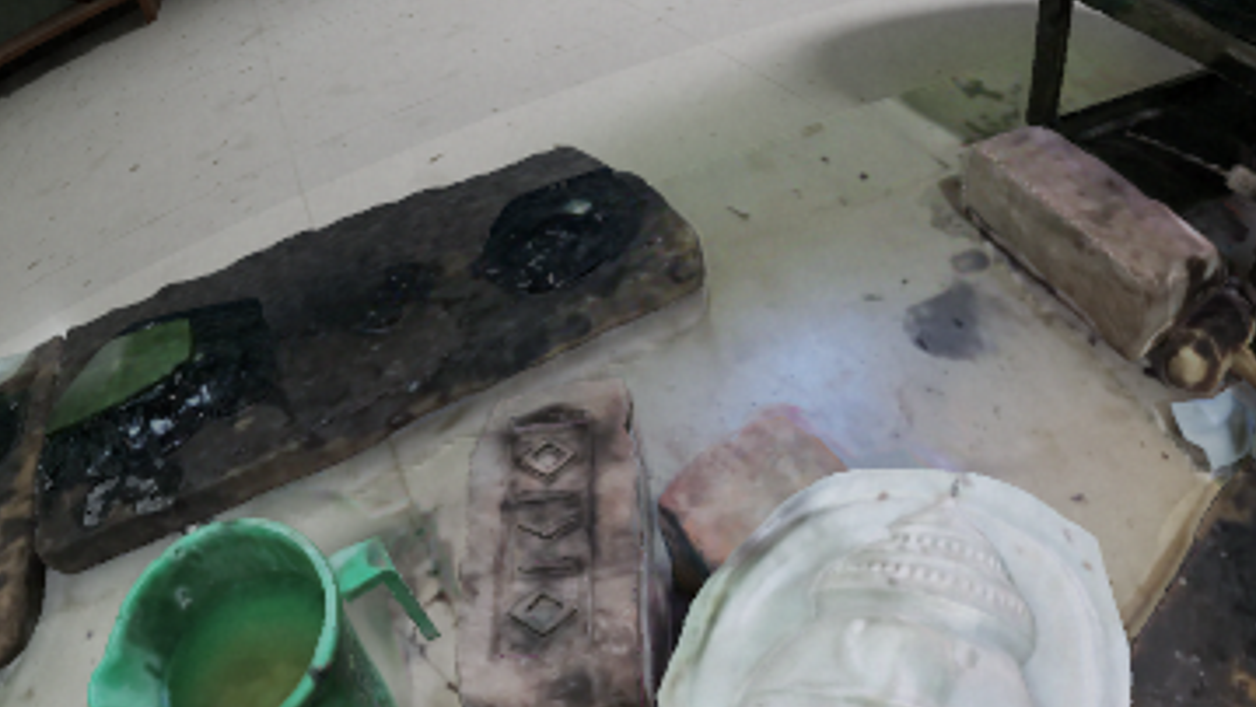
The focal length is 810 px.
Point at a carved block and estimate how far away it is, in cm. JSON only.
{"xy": [551, 491], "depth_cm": 49.7}
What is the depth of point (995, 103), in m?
0.921
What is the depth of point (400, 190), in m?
0.943
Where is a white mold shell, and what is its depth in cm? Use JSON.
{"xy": [869, 621], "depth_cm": 35.4}
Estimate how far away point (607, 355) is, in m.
0.687
